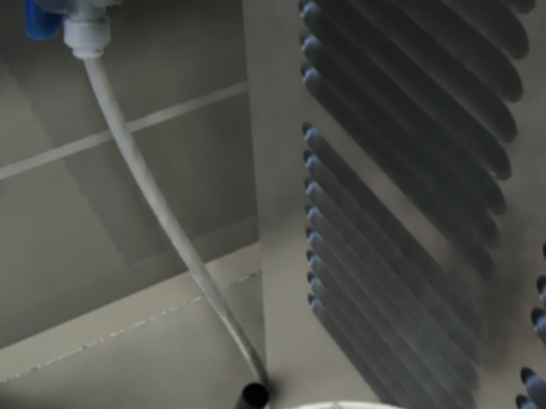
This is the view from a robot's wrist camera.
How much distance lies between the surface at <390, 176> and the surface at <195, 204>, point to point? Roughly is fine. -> The distance separating the surface at <390, 176> and the surface at <195, 204> is roughly 0.22 m.
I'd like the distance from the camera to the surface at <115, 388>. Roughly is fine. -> In this image, the depth of the surface at <115, 388> is roughly 0.55 m.
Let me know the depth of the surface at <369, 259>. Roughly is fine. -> Relative to the camera, the surface at <369, 259> sits at a depth of 0.35 m.
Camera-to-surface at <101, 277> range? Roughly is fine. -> From where the picture was taken, the surface at <101, 277> is about 0.52 m away.
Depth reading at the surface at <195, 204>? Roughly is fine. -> In camera coordinates, the surface at <195, 204> has a depth of 0.53 m.
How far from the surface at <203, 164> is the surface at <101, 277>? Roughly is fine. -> Going straight from the surface at <101, 277> to the surface at <203, 164> covers 0.07 m.
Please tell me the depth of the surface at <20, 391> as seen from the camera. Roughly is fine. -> The surface at <20, 391> lies at roughly 0.52 m from the camera.
